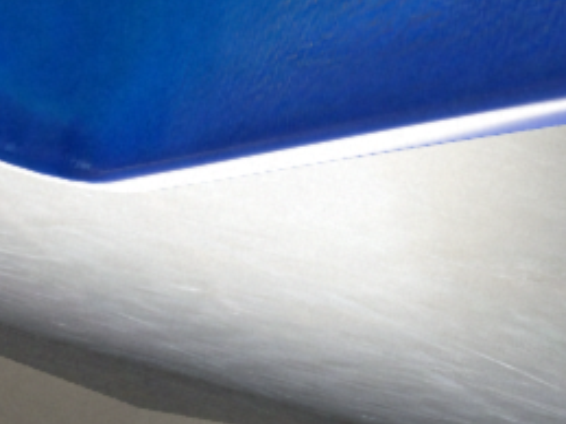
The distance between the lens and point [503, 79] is 32.7 cm.
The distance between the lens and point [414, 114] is 35.3 cm.
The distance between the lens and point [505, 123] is 33.6 cm.
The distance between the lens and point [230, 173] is 43.3 cm.
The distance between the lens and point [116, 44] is 48.9 cm.
